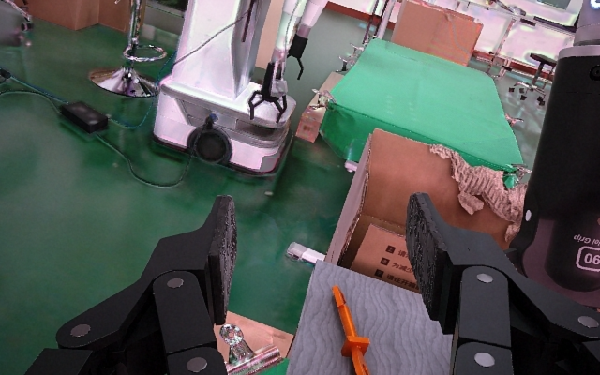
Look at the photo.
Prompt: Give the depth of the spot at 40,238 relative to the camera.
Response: 162 cm

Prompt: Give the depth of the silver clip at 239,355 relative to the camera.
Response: 58 cm

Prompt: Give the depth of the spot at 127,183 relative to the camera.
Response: 203 cm

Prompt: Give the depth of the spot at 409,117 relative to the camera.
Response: 155 cm

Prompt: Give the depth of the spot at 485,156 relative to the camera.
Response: 144 cm

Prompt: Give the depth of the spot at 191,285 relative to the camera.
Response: 11 cm

